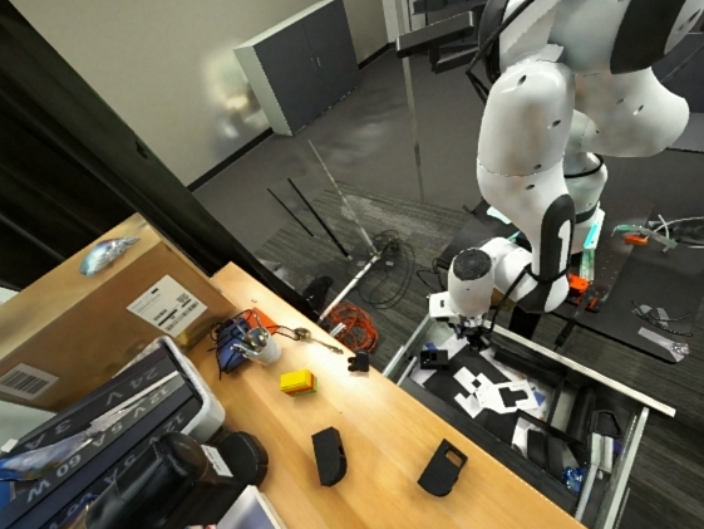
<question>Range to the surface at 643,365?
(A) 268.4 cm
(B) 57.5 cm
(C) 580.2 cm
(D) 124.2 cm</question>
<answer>D</answer>
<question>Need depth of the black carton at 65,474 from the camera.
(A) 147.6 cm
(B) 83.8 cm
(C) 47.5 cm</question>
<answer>C</answer>
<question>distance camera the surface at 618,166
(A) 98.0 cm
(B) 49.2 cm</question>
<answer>A</answer>
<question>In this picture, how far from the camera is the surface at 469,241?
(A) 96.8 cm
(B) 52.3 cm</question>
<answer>A</answer>
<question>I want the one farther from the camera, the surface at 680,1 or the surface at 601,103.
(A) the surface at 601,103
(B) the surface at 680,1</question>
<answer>A</answer>
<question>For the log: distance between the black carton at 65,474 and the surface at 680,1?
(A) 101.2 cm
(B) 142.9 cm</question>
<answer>A</answer>
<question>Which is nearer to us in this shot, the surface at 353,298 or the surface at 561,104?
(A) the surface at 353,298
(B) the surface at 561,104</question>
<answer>B</answer>
